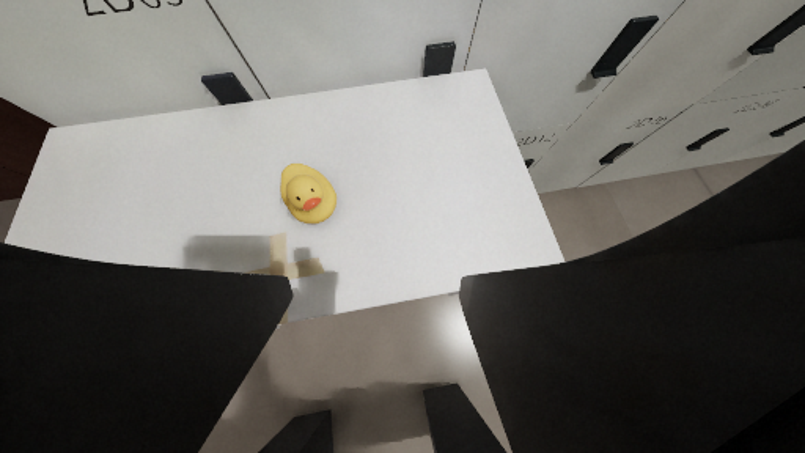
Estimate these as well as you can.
the yellow duck toy at 310,189 left/right from fingers ... left: 10.6 cm
the surface at 423,7 horizontal offset from tool tip ... right: 4.4 cm
L/R of the surface at 290,175 w.r.t. gripper ... left
the surface at 272,18 L/R of the gripper ... left
Vertical direction from the gripper's centerline to the surface at 272,18 in wrist view ... up
the surface at 423,7 vertical alignment error from the gripper axis, hand camera ... up: 19.4 cm
